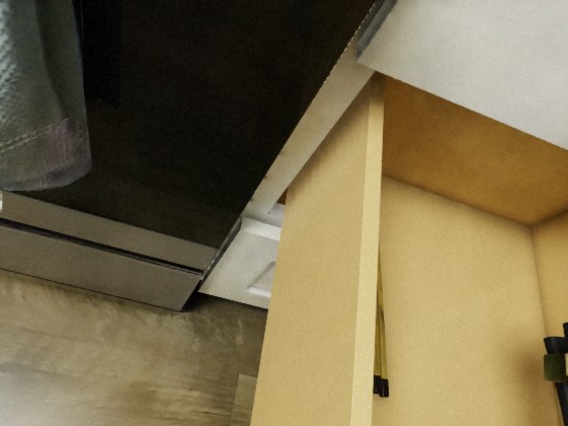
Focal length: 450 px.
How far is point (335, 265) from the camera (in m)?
0.343
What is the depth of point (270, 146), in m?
0.389
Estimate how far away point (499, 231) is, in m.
0.628
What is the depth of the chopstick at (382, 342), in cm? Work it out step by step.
Physical span ≈ 13.3 cm
Endpoints: (381, 274), (383, 397)
Span in the image = √((383 - 381)² + (397 - 274)²) = 123 px
Distance = focal length · physical span / span in the image = 450 · 13.3 / 123 = 48.7 cm
